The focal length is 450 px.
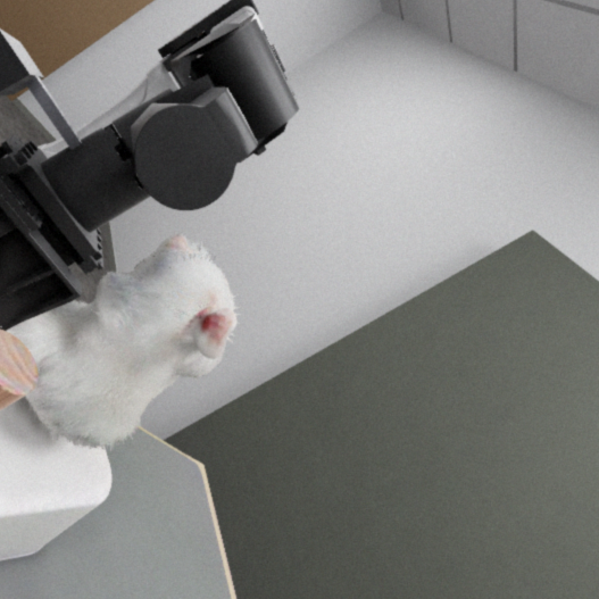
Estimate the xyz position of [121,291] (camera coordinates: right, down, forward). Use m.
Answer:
(-0.141, -0.007, 0.340)

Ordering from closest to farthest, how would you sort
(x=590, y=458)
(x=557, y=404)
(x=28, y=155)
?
(x=28, y=155) → (x=590, y=458) → (x=557, y=404)

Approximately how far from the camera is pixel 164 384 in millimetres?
406

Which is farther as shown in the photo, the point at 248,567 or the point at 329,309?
the point at 329,309

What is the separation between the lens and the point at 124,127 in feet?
0.954

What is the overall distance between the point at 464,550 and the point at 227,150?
148.0 centimetres

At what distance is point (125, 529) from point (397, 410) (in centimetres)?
125.0

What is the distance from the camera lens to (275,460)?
171.5 cm

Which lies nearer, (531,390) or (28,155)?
(28,155)

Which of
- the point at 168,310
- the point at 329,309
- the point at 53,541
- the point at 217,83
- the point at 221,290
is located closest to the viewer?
the point at 217,83

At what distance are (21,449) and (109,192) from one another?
0.224 m

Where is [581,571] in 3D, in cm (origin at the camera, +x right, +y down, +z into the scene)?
(73.2, 71.4, 126.9)

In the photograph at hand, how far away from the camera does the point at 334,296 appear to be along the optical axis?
2.219 meters

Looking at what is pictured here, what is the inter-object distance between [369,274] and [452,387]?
0.741 m

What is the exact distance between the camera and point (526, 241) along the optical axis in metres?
1.868

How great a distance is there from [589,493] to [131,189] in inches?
60.35

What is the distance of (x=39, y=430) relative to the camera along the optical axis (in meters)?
0.375

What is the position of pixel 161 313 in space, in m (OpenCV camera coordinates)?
(-0.109, 0.010, 0.343)

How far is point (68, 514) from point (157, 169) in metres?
0.324

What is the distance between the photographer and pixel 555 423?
4.862 feet

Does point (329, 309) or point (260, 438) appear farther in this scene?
point (329, 309)

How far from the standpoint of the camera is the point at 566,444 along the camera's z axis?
1.440 m

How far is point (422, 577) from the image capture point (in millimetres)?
1368
